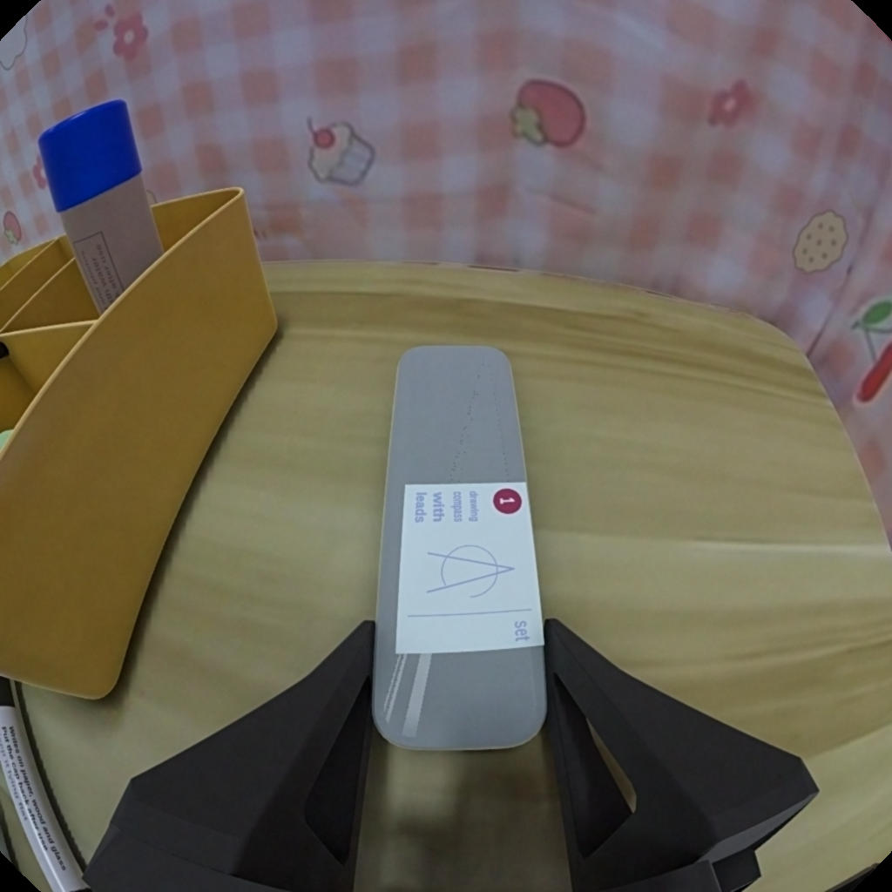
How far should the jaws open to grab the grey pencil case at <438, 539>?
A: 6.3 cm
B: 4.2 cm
B
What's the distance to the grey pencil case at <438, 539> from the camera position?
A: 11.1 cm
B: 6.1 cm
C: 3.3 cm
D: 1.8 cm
A
